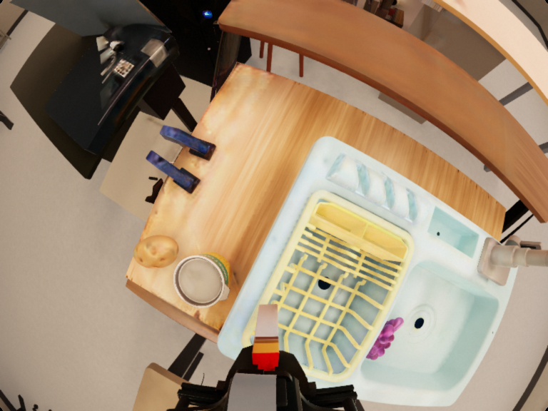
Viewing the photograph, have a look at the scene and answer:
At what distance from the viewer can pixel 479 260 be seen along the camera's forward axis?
21.8cm

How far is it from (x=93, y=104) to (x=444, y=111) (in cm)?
65.0

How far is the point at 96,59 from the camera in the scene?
0.396 metres

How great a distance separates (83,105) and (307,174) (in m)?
0.540

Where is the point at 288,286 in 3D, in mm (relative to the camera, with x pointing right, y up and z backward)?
(17, -94, -260)

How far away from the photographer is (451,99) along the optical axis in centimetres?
22.9

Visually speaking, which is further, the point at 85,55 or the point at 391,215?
the point at 85,55

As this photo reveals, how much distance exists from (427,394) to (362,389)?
11.8 cm

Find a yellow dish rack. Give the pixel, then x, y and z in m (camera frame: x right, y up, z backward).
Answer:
[342,214], at (0.068, -0.009, -0.226)

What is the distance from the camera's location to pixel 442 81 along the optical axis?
0.762ft

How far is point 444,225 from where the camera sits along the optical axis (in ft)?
0.855

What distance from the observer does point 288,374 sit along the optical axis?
0.252ft

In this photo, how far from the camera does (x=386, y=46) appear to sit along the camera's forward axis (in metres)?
0.236

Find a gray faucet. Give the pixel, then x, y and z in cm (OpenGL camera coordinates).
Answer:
(514, 253), at (29.0, -5.8, -17.2)

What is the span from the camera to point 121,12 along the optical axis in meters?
0.334

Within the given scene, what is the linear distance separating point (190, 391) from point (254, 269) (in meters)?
0.133

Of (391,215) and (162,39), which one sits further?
(162,39)

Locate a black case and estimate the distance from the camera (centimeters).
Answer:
[134,38], 40.0 centimeters

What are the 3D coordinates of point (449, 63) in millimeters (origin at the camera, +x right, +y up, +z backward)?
(264, 215, -237)

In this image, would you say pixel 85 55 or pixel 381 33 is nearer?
pixel 381 33
